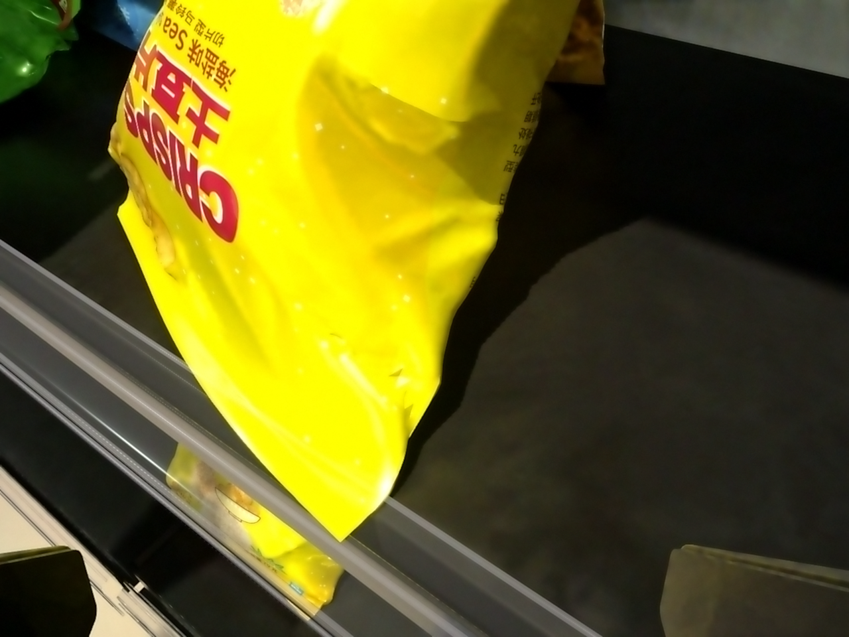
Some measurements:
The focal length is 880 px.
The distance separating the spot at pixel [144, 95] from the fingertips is 0.22 m.
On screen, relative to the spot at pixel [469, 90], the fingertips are lower.
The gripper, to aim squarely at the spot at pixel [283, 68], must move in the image up.
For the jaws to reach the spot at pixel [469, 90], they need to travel 0.02 m right, 0.01 m up and 0.16 m forward.
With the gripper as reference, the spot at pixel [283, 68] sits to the left.
